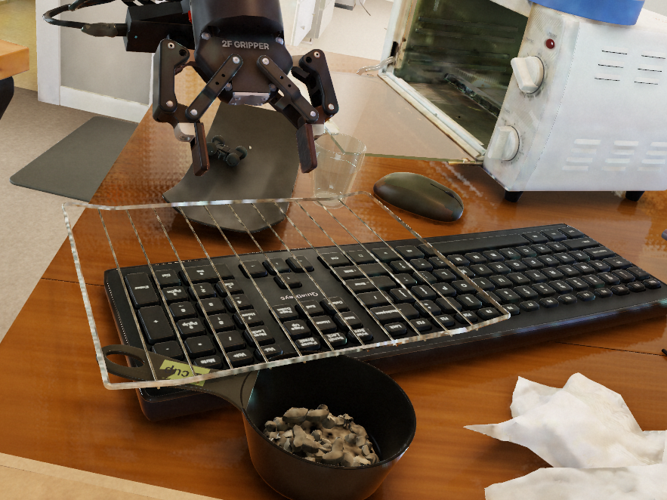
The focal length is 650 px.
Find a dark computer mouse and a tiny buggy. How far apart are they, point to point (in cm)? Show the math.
Dark computer mouse: at (428, 192), depth: about 63.5 cm
Tiny buggy: at (218, 140), depth: about 65.7 cm
Gap across the image: about 21.6 cm
Depth gap = 65.7 - 63.5 = 2.2 cm
Straight-line distance = sqrt(gap across the image^2 + depth gap^2) = sqrt(21.6^2 + 2.2^2) = 21.7 cm
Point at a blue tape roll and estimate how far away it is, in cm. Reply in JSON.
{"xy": [604, 4], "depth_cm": 61.0}
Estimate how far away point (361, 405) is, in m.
0.377
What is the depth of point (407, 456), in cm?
37.0
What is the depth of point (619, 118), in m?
0.678
